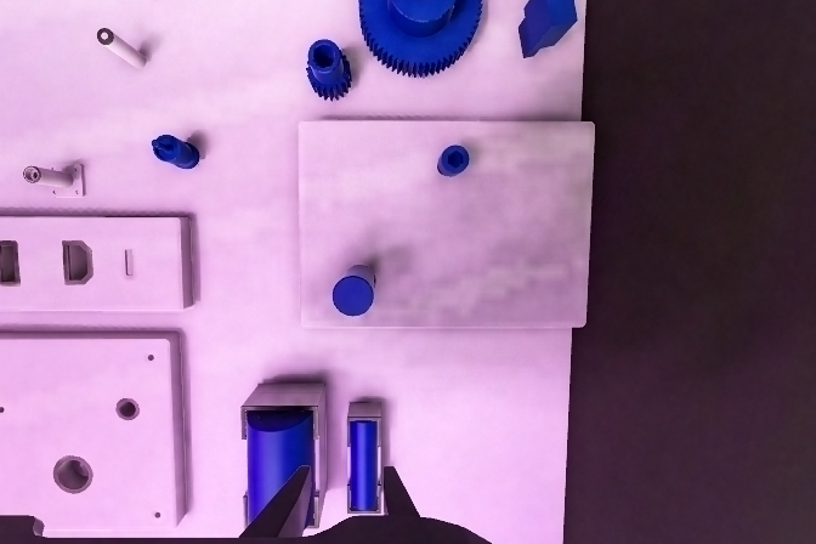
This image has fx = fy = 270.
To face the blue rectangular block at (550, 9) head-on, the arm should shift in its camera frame up.
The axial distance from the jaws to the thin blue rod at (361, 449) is 0.039 m.
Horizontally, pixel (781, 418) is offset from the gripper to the right.
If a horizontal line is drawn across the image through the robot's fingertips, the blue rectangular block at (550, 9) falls above it.
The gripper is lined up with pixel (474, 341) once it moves 0.067 m right and 0.032 m up.
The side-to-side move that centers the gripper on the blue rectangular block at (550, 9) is 0.089 m right.
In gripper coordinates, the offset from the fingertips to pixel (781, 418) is 0.258 m right, 0.019 m down and 0.061 m forward.
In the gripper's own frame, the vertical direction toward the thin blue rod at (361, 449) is down.
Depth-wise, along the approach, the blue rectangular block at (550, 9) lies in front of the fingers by 0.028 m.
